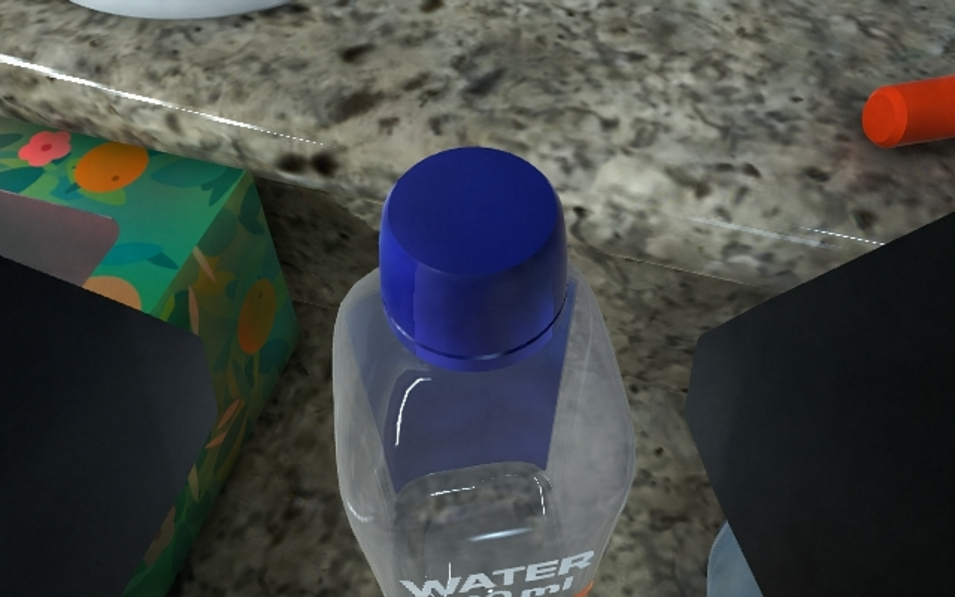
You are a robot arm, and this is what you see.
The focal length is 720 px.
Question: whats the distance gripper tips -> the spot at (902,227)
Answer: 15.5cm

Question: how much do we shift the wrist sideways to center the fingers on the spot at (184,111)
Answer: left 8.6cm

Question: In this picture, the spot at (630,352) is left of the gripper or right?
Answer: right

Question: How much further along its pointing direction must the tool tip go to reach the level of the spot at (630,352)?
Answer: 15.6cm

Question: What is the projected distance from the fingertips to the spot at (184,111) along the approach direction?
Answer: 14.9cm

